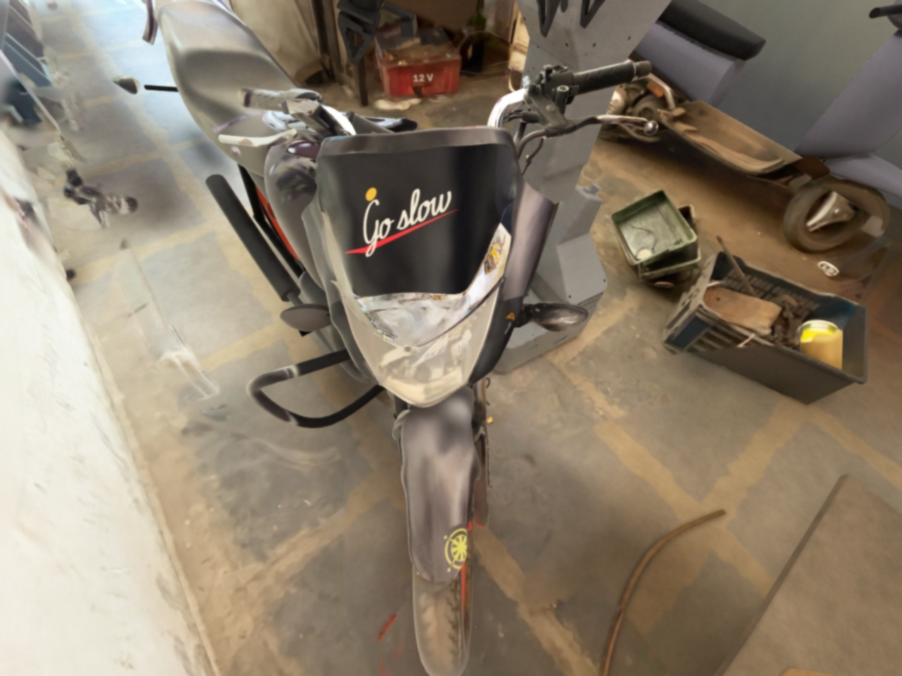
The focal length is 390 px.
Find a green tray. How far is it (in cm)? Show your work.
Pixel: (662, 228)
Endpoints: (620, 243), (680, 213)
Apparent span = √((680 - 620)² + (243 - 213)²) = 67 px
Real span ≈ 35.7 cm
Depth = focal length × real span / apparent span = 390 × 35.7 / 67 = 207.8 cm
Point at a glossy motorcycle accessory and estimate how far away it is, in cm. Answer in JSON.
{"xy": [534, 315], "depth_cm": 68.7}
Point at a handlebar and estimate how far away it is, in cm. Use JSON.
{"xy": [545, 98], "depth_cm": 64.0}
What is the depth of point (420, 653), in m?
0.78
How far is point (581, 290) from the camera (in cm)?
150.3
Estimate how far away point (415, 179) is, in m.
0.50
